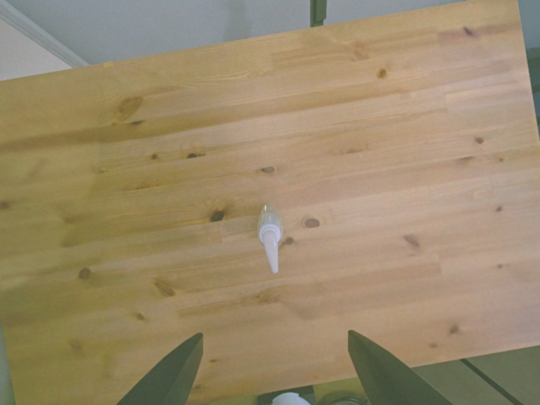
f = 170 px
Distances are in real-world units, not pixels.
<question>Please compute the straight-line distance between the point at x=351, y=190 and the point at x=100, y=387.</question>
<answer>The distance is about 67.3 centimeters.</answer>
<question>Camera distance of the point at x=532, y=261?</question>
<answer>About 36.0 centimeters.</answer>
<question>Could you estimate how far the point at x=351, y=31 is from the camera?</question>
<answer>35.6 centimeters, roughly.</answer>
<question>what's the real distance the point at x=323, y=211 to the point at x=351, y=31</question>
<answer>Estimated: 37.9 centimeters.</answer>
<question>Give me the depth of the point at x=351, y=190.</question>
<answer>35.8 centimeters or so.</answer>
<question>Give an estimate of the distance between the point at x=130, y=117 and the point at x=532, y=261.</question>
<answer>Straight line: 89.8 centimeters.</answer>
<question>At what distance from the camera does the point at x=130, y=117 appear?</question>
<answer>Around 35.6 centimeters.</answer>
